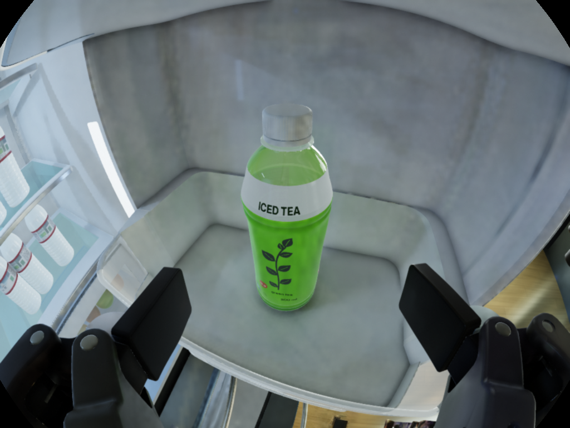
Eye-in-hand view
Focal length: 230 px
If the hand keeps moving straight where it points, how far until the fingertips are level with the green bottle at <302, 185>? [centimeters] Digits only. 4.8
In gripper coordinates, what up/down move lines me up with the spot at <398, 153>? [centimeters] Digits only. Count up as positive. 4.6
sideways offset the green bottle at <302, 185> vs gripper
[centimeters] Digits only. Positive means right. 0.5
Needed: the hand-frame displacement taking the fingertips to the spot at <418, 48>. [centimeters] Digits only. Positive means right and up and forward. (10.3, 13.9, 8.3)
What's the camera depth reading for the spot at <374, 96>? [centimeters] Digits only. 16.9
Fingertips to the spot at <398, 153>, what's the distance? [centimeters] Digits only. 17.0
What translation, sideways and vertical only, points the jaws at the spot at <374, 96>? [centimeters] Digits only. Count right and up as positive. (7.3, 9.6)
